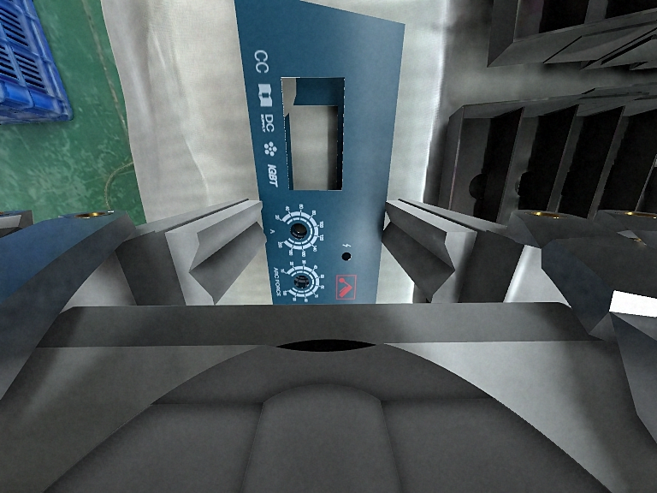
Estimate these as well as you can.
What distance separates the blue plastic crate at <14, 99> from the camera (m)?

about 0.615 m

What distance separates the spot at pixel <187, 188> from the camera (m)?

about 0.129 m

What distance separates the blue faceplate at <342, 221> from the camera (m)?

about 0.101 m

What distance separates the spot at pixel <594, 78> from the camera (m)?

about 0.117 m

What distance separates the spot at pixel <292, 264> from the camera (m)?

about 0.110 m

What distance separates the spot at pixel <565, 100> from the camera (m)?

about 0.088 m

